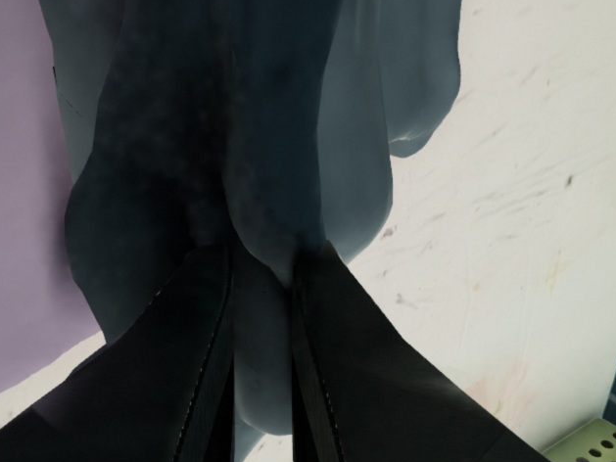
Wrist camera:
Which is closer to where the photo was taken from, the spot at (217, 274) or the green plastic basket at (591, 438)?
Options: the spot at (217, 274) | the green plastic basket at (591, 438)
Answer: the spot at (217, 274)
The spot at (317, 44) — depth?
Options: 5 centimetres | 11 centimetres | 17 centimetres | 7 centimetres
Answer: 11 centimetres
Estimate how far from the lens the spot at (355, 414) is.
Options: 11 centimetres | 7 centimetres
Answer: 7 centimetres
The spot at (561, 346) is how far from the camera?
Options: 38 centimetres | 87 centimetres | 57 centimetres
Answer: 57 centimetres
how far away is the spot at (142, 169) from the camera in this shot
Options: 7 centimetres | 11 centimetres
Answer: 11 centimetres
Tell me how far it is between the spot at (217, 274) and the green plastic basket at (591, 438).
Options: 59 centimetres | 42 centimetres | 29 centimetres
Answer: 59 centimetres
